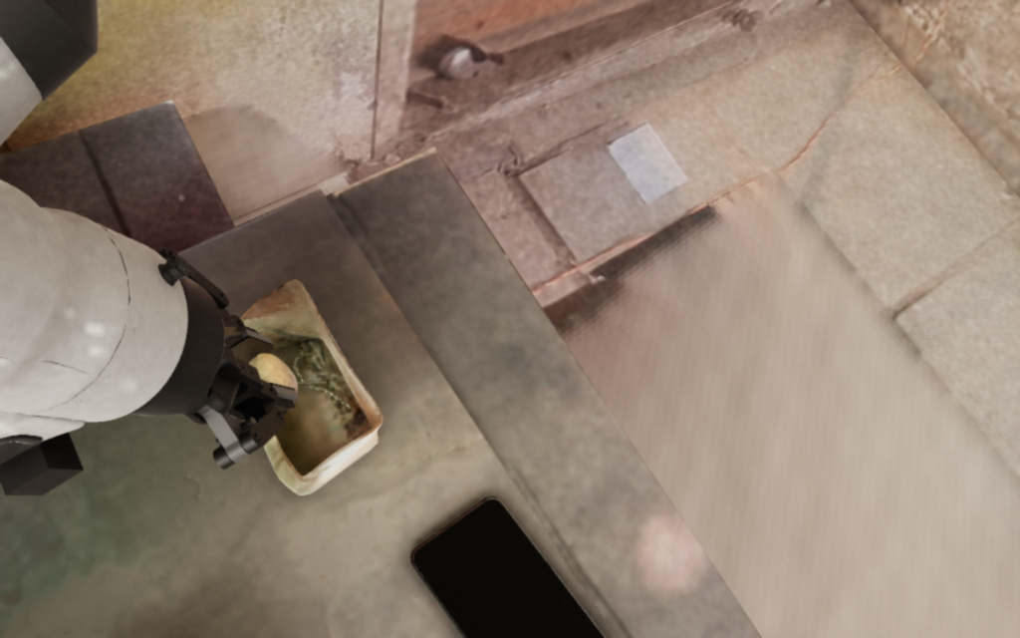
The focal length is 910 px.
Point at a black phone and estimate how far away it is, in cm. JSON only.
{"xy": [471, 572], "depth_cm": 64.8}
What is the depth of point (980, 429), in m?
1.772
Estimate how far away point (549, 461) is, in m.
0.706
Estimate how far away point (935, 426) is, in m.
1.758
